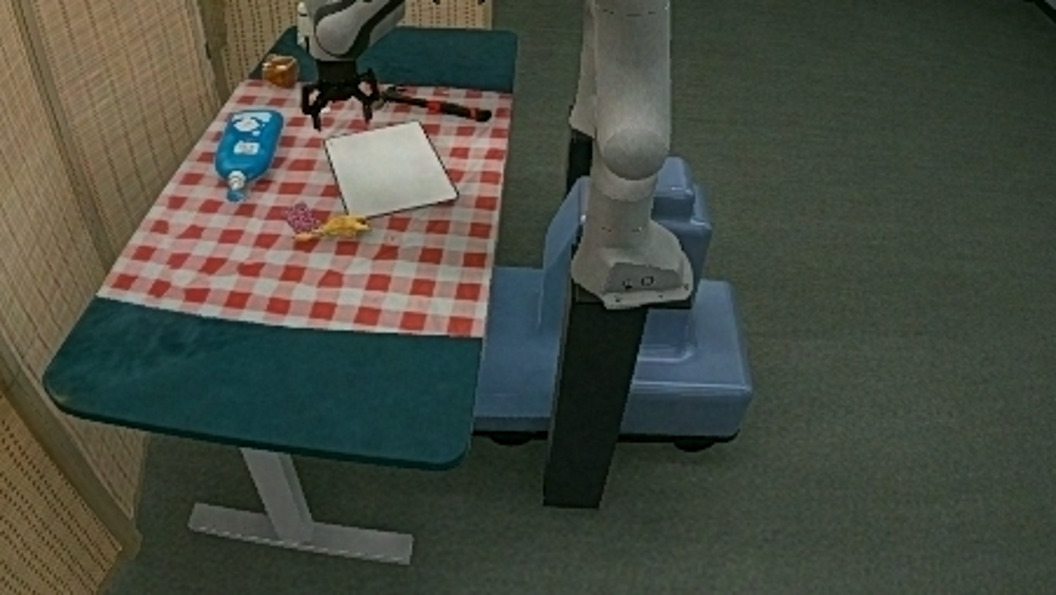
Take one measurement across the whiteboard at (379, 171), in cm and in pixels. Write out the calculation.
Physical size ≈ 22.9 cm
Edge pixels: (335, 181), (439, 159)
Apparent size = sqrt((439 - 335)^2 + (181 - 159)^2) = 106 px
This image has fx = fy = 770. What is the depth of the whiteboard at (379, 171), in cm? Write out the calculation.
Depth = focal length * physical size / apparent size = 770 * 22.9 / 106 = 166.3 cm
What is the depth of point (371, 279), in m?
1.376
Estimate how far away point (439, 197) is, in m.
1.547
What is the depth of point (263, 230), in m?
1.484
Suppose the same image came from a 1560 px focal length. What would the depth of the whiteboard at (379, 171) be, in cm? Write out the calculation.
Depth = focal length * physical size / apparent size = 1560 * 22.9 / 106 = 337.0 cm
